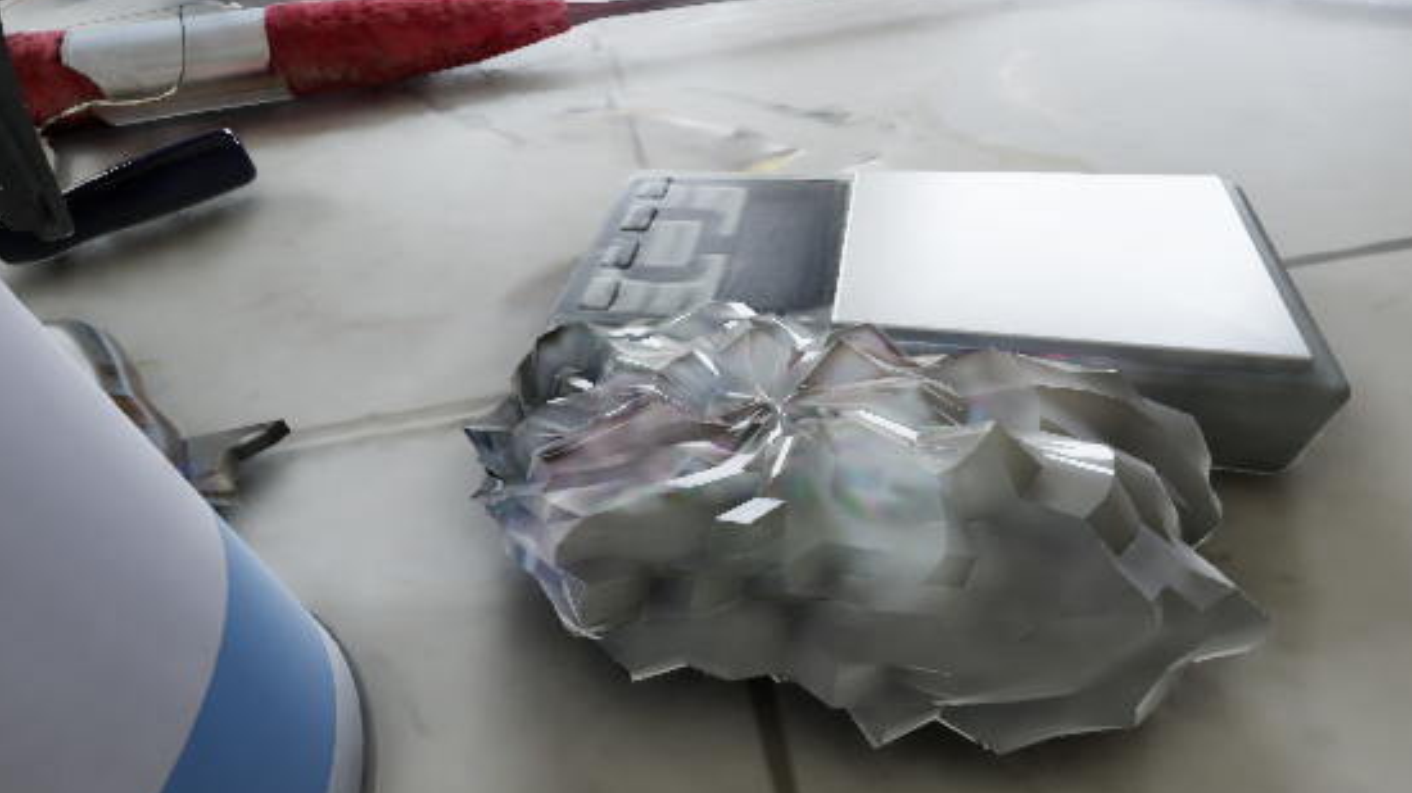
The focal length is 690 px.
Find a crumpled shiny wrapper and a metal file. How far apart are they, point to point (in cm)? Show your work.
Crumpled shiny wrapper: at (840, 514), depth ≈ 7.3 cm
Metal file: at (224, 165), depth ≈ 20.3 cm
Gap across the image ≈ 16.6 cm
Depth gap = 20.3 - 7.3 = 13.0 cm
Distance = √(gap across the image² + depth gap²) = √(16.6² + 13.0²) = 21.1 cm
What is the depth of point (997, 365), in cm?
8.1
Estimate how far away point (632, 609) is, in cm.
8.0
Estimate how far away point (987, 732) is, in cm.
7.4
